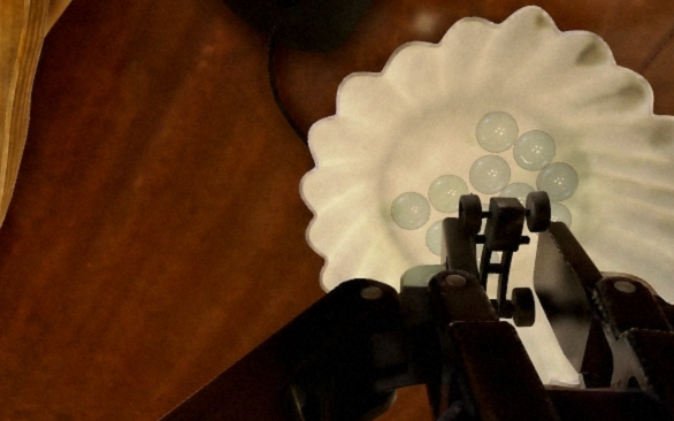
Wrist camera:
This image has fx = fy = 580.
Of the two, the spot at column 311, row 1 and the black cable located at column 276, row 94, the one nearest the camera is the spot at column 311, row 1.
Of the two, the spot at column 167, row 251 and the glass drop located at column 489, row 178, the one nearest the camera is the glass drop located at column 489, row 178.
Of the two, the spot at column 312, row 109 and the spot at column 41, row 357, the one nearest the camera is the spot at column 312, row 109.
